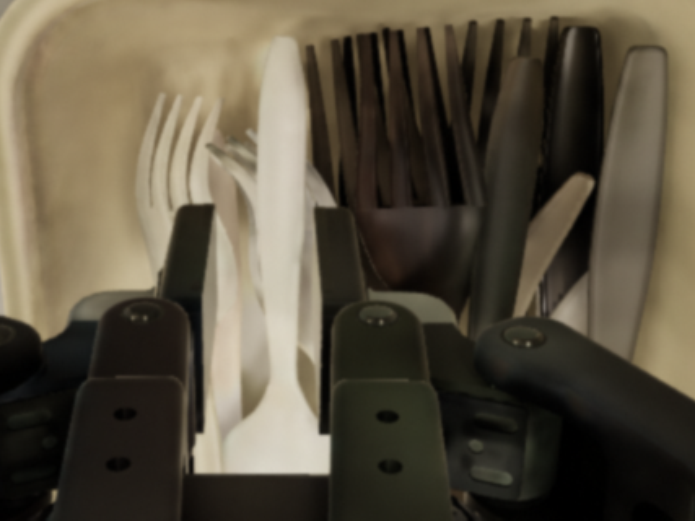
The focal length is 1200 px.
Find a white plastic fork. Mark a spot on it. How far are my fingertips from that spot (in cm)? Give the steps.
Where the fingertips would meet: pixel (265, 260), depth ≈ 20.4 cm
White plastic fork: pixel (157, 241), depth ≈ 27.7 cm
Forward = object depth − fingertip depth = 27.7 − 20.4 = 7.3 cm
Right of the fingertips ≈ -2.6 cm
Down from the fingertips ≈ 0.4 cm
Distance = √(forward² + right² + down²) = √(7.3² + (-2.6)² + 0.4²) = 7.8 cm
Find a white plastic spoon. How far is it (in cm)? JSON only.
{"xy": [297, 442], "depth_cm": 27.7}
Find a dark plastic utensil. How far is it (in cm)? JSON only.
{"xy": [502, 271], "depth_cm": 25.7}
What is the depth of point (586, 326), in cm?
27.3
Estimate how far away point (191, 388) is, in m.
0.161
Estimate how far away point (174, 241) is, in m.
0.185
